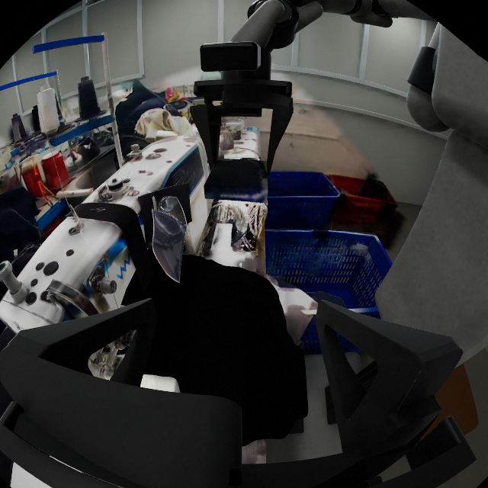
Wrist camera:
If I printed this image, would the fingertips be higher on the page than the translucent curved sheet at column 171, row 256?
No.
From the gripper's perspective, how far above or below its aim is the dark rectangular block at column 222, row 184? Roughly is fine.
Around 2 inches up, I think.
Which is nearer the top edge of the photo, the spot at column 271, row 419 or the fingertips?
The fingertips are nearer the top of the photo than the spot at column 271, row 419.
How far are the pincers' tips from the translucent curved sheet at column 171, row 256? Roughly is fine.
Close to 7 inches.
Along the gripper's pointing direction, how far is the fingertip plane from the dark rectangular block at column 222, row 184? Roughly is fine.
4 inches.
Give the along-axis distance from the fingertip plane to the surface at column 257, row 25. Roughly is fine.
About 5 inches.
